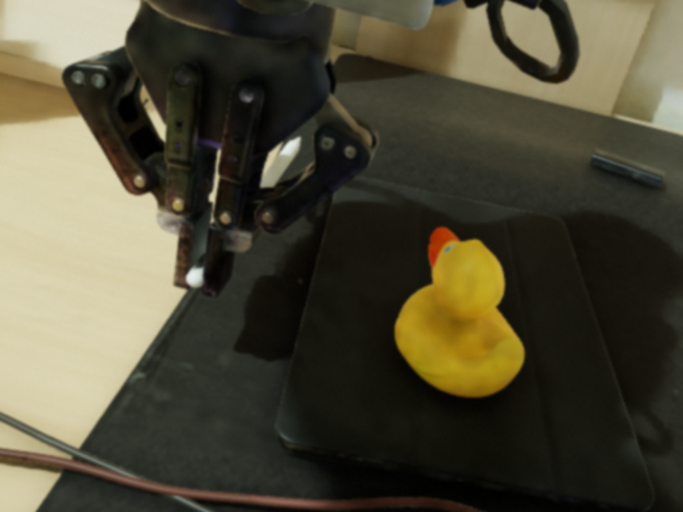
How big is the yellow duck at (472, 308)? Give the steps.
Actual span ≈ 7.0 cm
Edge pixels: (440, 389), (494, 256)
Apparent span = √((494 − 440)² + (389 − 256)²) = 144 px
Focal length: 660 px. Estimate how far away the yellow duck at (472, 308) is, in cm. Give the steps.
Depth = focal length × actual span / apparent span = 660 × 7.0 / 144 = 32.1 cm
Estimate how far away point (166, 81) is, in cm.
26.0
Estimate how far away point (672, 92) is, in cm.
79.8
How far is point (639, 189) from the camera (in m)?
0.58
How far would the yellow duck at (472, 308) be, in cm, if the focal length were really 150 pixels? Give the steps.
Depth = focal length × actual span / apparent span = 150 × 7.0 / 144 = 7.3 cm
